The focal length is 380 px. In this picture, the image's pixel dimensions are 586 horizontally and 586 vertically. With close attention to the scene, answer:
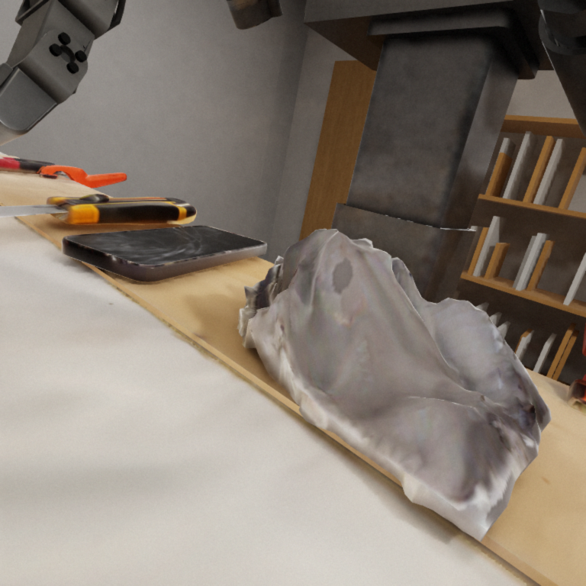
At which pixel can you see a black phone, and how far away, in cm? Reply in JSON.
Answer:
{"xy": [217, 249], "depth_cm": 30.1}

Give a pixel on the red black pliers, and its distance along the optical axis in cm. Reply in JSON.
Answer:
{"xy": [31, 166], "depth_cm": 57.0}

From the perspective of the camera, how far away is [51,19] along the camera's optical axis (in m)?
0.147

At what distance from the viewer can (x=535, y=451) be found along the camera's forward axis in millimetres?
122

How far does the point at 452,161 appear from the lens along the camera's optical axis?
0.385 m

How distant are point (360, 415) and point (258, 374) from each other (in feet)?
0.155

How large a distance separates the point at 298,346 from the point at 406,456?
5.7 centimetres

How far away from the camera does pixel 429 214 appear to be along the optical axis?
0.402m

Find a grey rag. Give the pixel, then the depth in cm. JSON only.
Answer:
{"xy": [352, 302], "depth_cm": 15.6}

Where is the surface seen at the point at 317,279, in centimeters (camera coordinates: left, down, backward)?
(-1.0, -0.6, -16.0)

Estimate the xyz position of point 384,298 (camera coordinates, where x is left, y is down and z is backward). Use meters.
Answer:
(-0.038, 0.002, -0.160)

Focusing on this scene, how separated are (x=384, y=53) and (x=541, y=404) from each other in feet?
1.347

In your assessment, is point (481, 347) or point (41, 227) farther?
point (41, 227)

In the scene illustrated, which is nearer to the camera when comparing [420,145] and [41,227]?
[41,227]

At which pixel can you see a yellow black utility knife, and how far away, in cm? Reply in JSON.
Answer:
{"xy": [179, 210], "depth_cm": 41.0}

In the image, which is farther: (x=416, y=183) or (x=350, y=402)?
(x=416, y=183)

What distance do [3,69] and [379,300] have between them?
16.4 cm

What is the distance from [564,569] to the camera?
9.6 centimetres

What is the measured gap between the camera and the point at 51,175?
0.574m

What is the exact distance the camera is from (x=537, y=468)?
0.133 m

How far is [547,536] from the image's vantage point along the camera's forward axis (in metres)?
0.105

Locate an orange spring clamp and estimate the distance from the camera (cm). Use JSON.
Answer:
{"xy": [101, 178], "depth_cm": 62.9}
